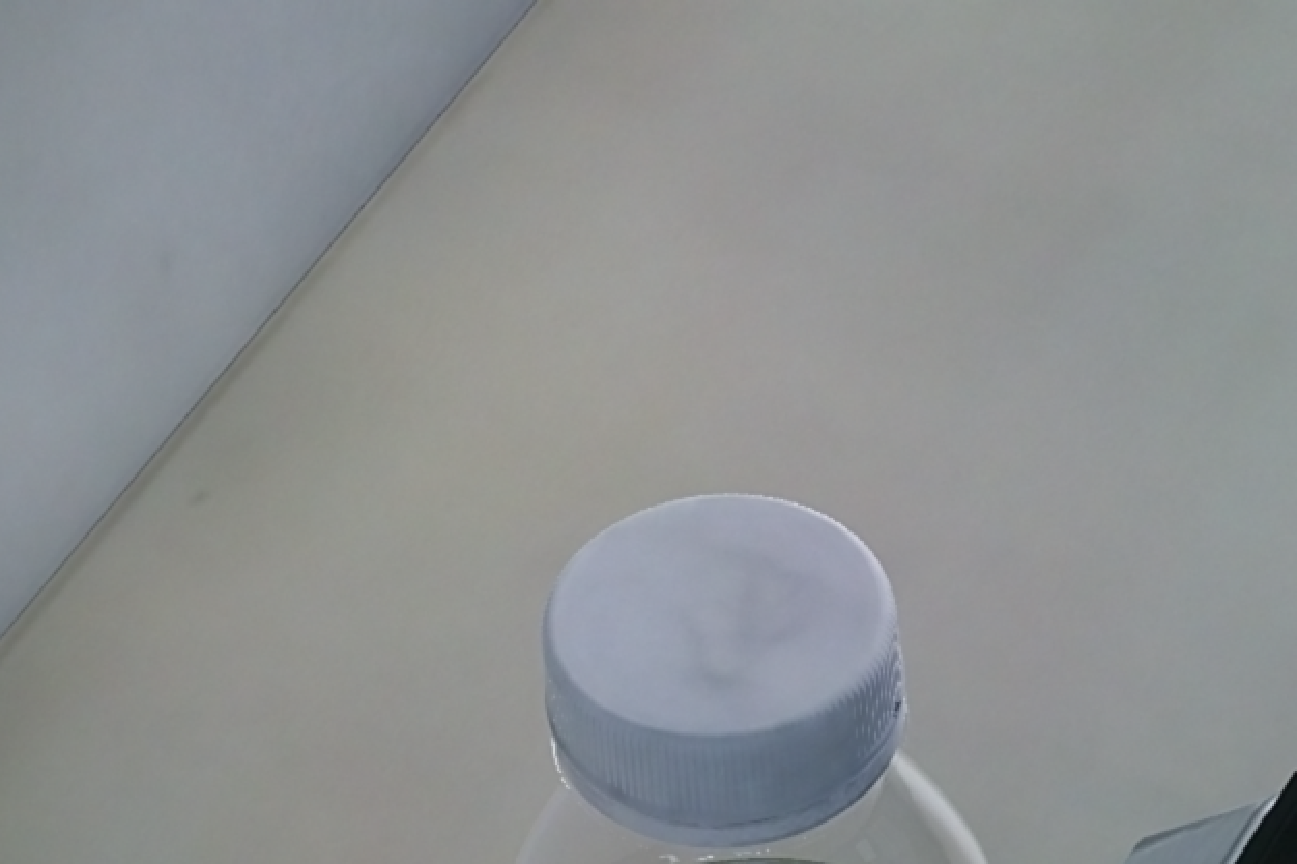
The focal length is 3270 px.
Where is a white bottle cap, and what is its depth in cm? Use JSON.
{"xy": [717, 672], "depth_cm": 35.7}
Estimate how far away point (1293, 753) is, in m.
0.64
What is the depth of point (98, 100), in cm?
66.1
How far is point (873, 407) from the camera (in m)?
0.72
